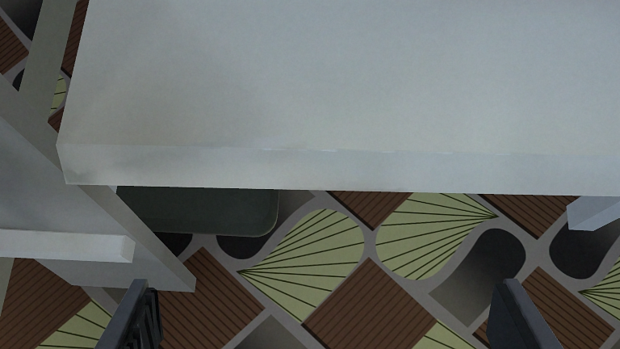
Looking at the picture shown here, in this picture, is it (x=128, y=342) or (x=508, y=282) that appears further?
(x=508, y=282)

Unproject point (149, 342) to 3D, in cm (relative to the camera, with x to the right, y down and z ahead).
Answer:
(-4.4, 4.6, 14.9)

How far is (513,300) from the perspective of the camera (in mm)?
148

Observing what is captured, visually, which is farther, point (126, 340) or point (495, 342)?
point (495, 342)

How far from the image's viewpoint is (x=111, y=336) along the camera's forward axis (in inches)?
5.28

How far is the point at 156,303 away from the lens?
0.154 meters

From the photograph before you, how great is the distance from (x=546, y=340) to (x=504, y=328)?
15mm

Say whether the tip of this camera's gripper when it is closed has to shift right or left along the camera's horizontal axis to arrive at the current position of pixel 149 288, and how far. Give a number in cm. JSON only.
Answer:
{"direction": "left", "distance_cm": 5.0}

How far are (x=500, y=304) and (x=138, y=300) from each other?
0.325 ft

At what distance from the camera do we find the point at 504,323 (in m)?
0.147

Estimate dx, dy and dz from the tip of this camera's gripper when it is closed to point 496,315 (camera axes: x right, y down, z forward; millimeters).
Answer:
(48, 1, -6)

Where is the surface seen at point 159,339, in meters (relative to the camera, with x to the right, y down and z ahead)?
(-0.044, 0.048, 0.159)

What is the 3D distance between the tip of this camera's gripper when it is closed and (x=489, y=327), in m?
0.048

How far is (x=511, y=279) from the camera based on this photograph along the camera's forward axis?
0.155 meters

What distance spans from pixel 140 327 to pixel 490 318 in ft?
0.322

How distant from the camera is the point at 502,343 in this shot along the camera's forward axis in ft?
0.488

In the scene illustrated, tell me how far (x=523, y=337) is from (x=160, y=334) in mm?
100

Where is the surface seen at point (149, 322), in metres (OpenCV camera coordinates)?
(-0.043, 0.040, 0.147)

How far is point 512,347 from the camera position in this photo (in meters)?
0.142

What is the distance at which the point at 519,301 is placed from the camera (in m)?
0.146

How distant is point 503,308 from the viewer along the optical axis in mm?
148
